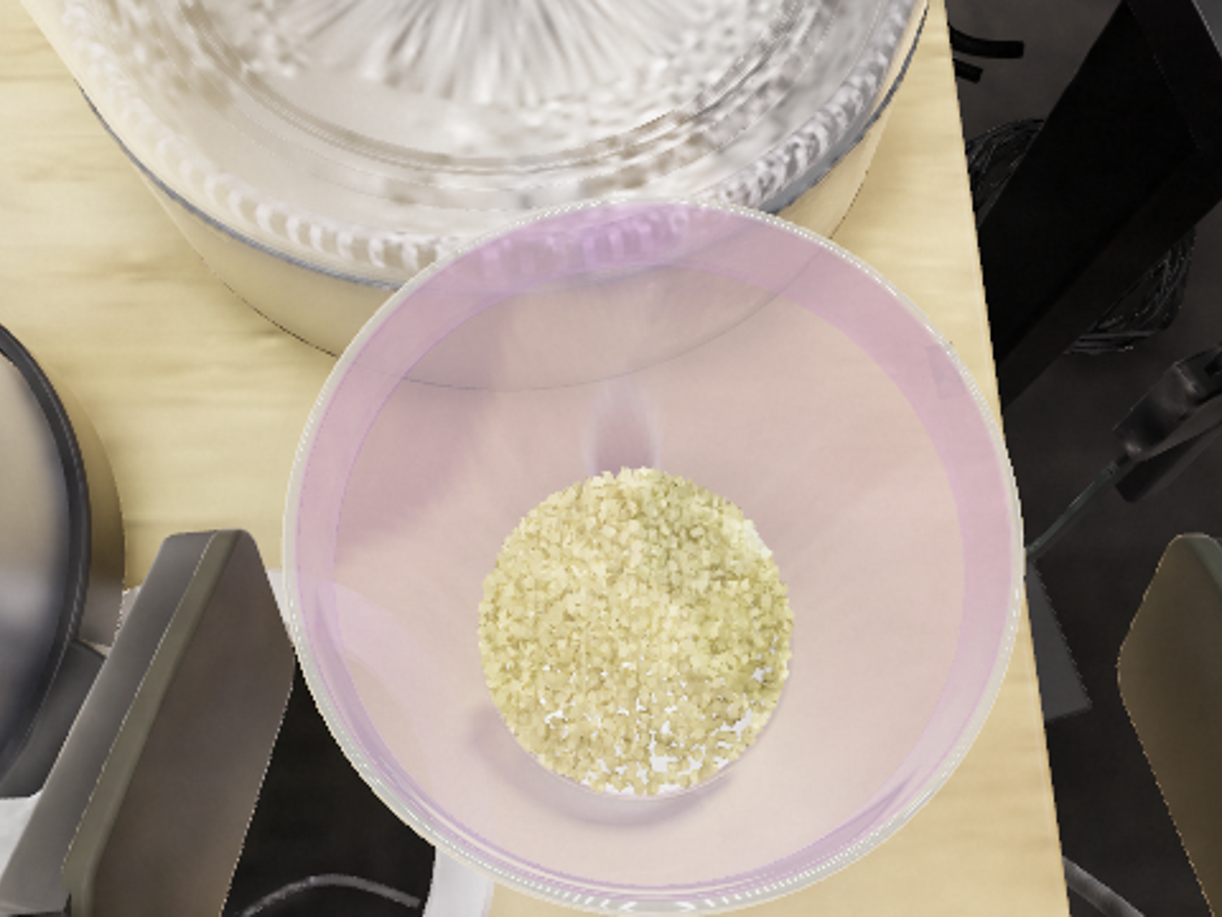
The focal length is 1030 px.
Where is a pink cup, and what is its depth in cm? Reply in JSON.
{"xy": [428, 429], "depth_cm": 13.2}
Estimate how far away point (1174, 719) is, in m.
0.095
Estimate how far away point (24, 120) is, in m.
0.212
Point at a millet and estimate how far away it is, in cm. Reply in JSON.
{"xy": [716, 638], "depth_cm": 17.4}
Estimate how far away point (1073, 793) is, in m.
0.933
